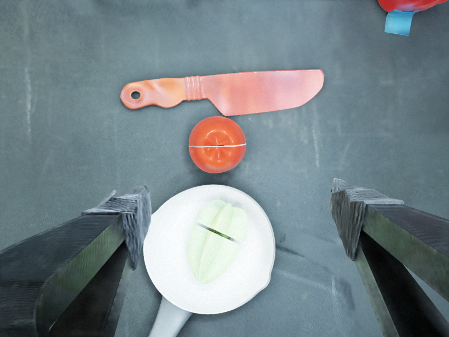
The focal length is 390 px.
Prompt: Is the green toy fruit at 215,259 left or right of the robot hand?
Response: left

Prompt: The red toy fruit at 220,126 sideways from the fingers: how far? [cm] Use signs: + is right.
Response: -0.7

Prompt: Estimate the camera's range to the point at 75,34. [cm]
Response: 38.0

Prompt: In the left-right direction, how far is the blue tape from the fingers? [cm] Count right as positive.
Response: +17.2

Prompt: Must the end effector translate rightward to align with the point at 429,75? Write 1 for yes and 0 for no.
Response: 1

